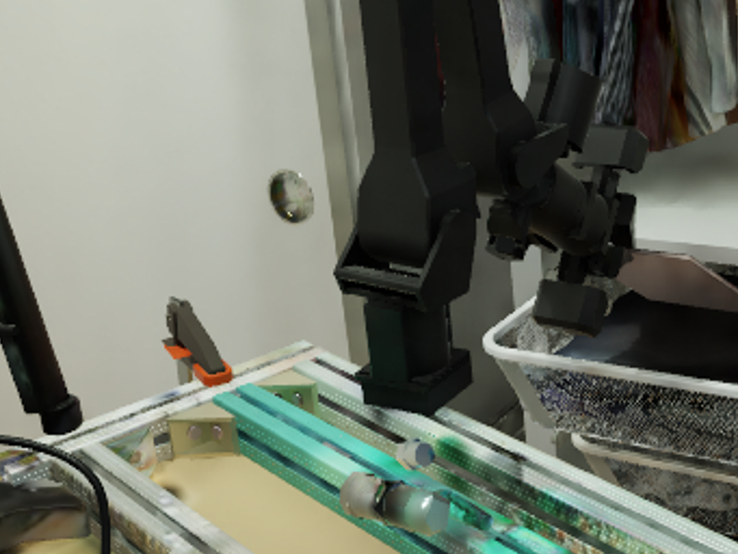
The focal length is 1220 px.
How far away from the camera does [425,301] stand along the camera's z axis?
33.06 inches

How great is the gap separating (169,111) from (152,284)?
0.778 ft

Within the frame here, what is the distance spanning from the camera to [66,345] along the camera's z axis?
1.69 metres

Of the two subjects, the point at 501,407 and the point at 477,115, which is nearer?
the point at 477,115

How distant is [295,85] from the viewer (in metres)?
1.30

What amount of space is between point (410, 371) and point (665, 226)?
49.6 cm

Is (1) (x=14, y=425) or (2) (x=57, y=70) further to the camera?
(1) (x=14, y=425)

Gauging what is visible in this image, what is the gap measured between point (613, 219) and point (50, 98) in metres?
0.80

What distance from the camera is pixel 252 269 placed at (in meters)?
1.43

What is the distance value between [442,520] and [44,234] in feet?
3.61

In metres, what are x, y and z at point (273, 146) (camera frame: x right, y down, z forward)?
(-0.104, -0.144, 1.349)

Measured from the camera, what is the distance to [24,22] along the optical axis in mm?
1514

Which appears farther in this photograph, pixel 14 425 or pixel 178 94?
pixel 14 425

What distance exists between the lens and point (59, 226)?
63.38 inches

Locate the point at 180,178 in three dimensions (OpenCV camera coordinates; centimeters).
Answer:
(-22.0, -11.6, 145.1)

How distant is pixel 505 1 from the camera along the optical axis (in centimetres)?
130.1

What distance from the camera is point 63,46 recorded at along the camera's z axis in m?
1.49

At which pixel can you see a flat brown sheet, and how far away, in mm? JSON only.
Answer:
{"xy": [687, 286], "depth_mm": 1185}
